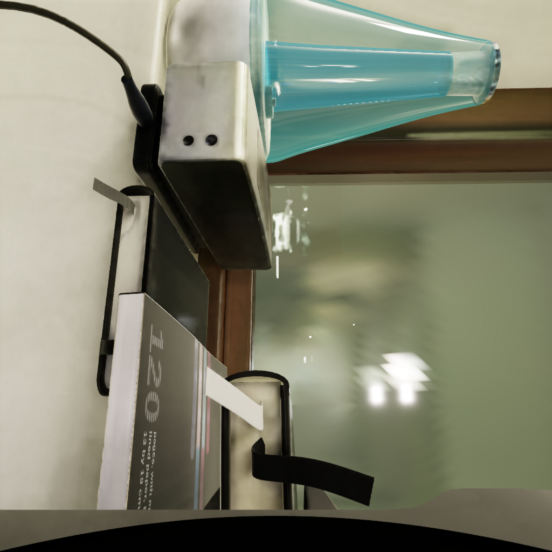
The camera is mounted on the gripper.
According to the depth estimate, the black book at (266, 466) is 9.3 cm from the camera.
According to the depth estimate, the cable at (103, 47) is 20.0 cm from the camera.
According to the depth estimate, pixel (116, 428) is 14.8 cm from the camera.
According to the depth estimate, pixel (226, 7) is 26.6 cm from the camera.
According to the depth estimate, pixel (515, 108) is 41.4 cm from the camera.
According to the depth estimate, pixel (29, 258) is 23.1 cm from the camera.
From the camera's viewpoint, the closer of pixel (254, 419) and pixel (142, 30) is pixel (254, 419).
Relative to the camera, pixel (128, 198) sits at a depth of 19.9 cm.
